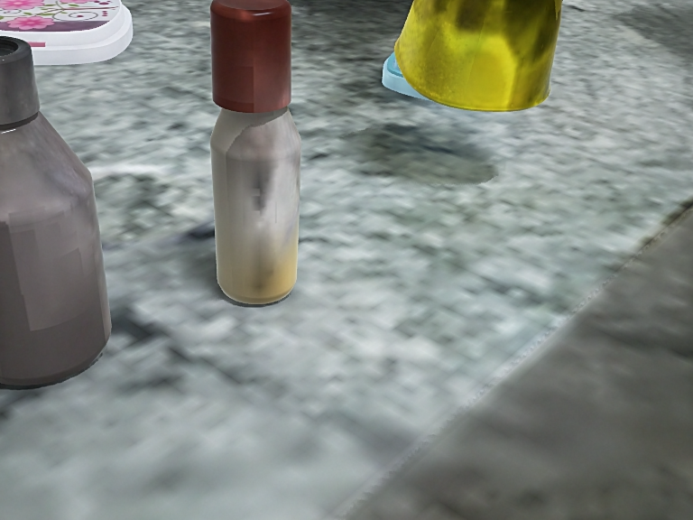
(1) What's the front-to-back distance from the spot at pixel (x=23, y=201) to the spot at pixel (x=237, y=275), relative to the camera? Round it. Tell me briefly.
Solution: Close to 10 centimeters.
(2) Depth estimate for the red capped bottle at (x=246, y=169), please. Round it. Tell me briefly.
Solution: 38 centimeters from the camera.
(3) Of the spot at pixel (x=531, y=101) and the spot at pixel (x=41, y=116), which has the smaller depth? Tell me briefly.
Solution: The spot at pixel (x=41, y=116) is closer to the camera.
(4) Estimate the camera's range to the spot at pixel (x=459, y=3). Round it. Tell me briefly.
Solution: That's 48 centimeters.
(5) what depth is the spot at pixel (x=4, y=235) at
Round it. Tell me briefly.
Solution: I'd say 32 centimeters.
